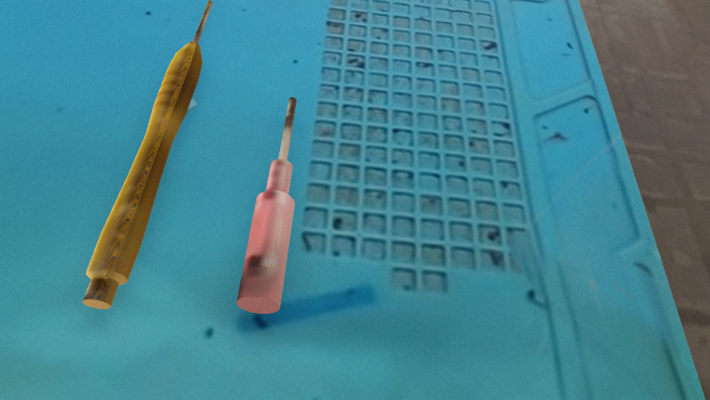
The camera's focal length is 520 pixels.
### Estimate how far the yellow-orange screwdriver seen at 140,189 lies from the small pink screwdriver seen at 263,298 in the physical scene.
1.8 inches

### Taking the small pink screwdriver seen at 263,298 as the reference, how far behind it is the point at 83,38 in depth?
2.0 inches

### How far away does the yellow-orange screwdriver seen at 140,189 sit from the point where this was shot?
5.2 inches

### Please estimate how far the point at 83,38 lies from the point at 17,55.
0.8 inches

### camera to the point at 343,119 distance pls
6.3 inches

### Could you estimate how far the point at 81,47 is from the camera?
6.5 inches

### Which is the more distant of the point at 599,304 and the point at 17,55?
the point at 17,55

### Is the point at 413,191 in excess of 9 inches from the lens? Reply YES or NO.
NO

